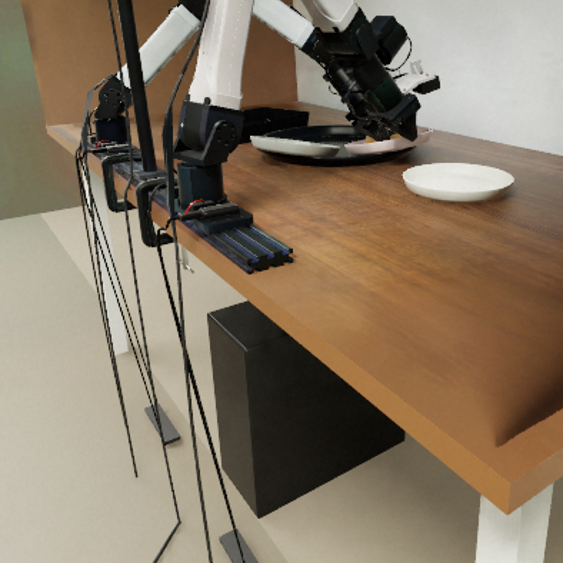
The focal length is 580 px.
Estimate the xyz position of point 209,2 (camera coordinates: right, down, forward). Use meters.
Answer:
(-0.096, -0.372, 0.754)

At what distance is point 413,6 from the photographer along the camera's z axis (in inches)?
55.31

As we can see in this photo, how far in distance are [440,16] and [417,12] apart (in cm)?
8.5

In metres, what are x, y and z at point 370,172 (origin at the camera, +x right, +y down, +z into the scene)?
(0.171, -0.208, 1.085)

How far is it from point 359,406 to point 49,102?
118.6cm

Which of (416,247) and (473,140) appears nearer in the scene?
(416,247)

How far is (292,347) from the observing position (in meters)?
1.209

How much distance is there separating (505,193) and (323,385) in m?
0.596

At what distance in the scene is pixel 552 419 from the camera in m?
0.423

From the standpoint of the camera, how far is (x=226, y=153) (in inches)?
31.42

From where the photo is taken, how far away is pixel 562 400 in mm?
440

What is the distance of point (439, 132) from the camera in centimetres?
142.1

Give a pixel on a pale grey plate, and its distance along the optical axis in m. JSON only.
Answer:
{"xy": [272, 143], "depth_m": 1.093}

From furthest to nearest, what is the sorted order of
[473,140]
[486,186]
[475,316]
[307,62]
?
[307,62]
[473,140]
[486,186]
[475,316]

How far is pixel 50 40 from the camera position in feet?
5.306

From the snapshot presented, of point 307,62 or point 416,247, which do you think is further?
point 307,62

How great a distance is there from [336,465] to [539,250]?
33.73 inches

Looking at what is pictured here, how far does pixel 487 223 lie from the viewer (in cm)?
80.0
